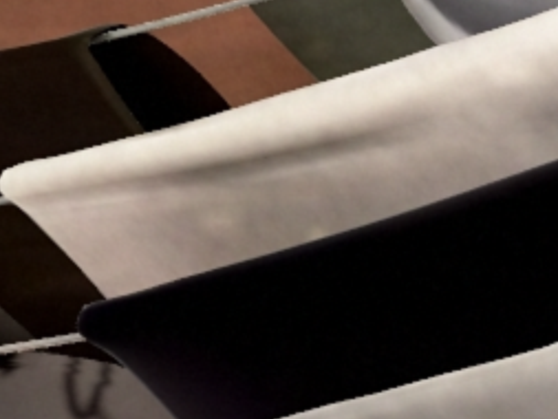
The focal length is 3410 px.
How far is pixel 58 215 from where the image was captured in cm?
108.7

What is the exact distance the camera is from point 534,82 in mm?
965

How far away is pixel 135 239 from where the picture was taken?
3.556 ft

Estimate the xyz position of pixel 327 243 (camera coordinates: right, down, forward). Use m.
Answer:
(0.014, 0.010, 0.955)

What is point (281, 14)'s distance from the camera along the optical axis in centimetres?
114.5

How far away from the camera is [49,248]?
122.5cm

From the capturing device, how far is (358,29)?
1142mm

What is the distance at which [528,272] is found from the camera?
2.978 feet

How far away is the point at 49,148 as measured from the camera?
117.3cm

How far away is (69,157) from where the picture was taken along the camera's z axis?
1069 millimetres
